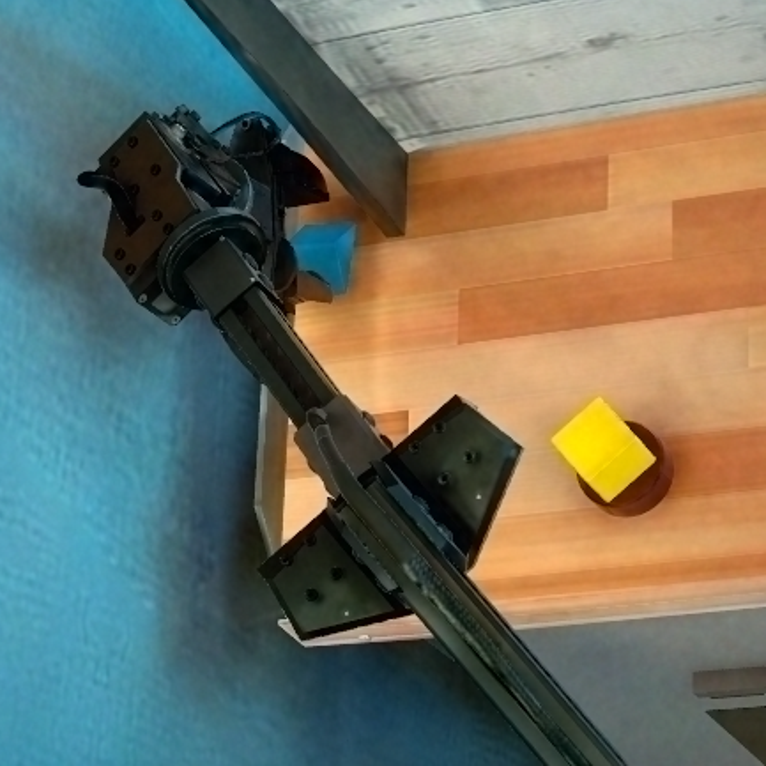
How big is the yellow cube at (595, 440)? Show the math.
Actual size ≈ 3.9 cm
Endpoints: (574, 417), (631, 481)
Size in pixels = √((631 − 574)² + (481 − 417)²) = 86 px
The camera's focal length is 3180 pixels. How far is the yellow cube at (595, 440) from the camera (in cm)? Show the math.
Depth = focal length × actual size ÷ size in pixels = 3180 × 3.9 ÷ 86 = 144.2 cm
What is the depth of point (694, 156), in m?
1.505
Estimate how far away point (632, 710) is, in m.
1.641
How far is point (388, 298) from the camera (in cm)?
155.1
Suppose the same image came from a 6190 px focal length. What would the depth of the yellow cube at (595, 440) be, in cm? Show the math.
Depth = focal length × actual size ÷ size in pixels = 6190 × 3.9 ÷ 86 = 280.7 cm
